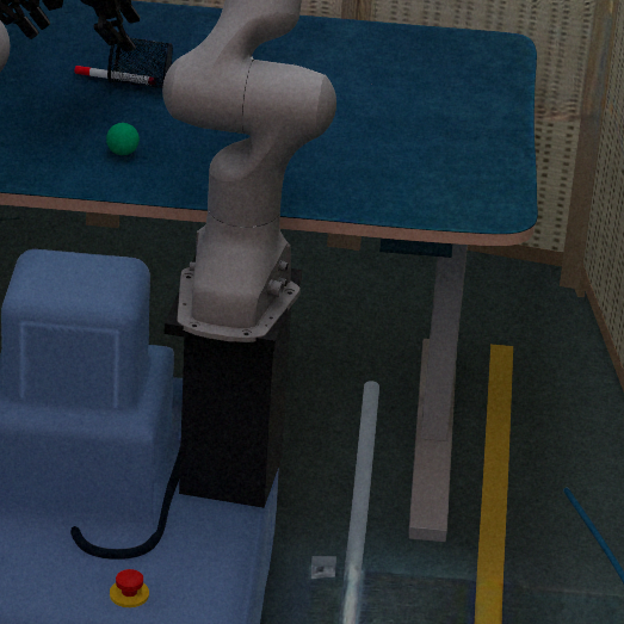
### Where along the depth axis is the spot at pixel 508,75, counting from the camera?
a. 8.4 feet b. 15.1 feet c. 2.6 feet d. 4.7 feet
b

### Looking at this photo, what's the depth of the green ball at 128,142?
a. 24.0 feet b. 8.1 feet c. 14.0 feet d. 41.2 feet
c

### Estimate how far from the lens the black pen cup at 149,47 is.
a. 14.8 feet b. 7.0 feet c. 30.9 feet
a

